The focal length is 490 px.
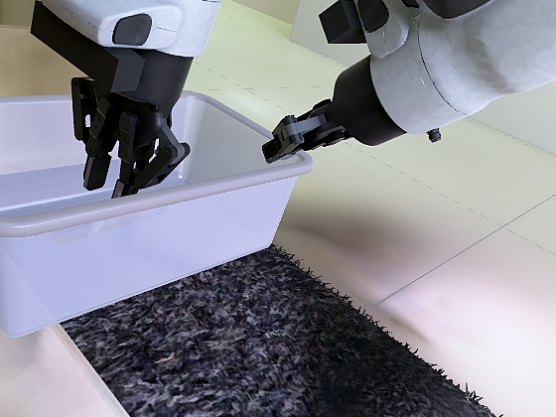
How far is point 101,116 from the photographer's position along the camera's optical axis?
444 mm

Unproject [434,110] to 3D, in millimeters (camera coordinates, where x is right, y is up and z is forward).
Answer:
(119, 74, 375)

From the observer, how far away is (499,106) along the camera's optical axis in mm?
1740

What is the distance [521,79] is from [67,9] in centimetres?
31.0

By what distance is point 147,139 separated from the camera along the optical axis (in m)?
0.44

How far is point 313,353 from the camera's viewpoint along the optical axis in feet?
1.75

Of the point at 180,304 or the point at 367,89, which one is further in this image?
the point at 180,304

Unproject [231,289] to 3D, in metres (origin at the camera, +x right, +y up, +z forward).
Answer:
(-0.056, -0.099, 0.599)

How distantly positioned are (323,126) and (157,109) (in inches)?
5.69

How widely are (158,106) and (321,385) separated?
0.31m

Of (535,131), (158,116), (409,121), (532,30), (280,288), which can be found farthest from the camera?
(535,131)

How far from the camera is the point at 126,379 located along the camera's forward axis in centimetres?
44.9

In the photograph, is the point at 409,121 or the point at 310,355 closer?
the point at 409,121

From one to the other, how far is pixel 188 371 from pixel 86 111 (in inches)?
10.54

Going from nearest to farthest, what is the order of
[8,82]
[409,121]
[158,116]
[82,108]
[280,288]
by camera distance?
1. [409,121]
2. [158,116]
3. [82,108]
4. [8,82]
5. [280,288]

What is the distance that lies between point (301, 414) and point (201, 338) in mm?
131

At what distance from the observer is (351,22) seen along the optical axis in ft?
1.29

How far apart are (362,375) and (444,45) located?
1.121 ft

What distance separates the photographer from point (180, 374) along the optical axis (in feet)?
1.54

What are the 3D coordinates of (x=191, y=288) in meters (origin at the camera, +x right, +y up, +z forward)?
(-0.103, -0.095, 0.583)

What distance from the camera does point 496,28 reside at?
31.8 cm

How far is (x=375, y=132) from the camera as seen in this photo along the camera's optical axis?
1.384 feet

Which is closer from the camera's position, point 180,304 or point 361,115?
point 361,115
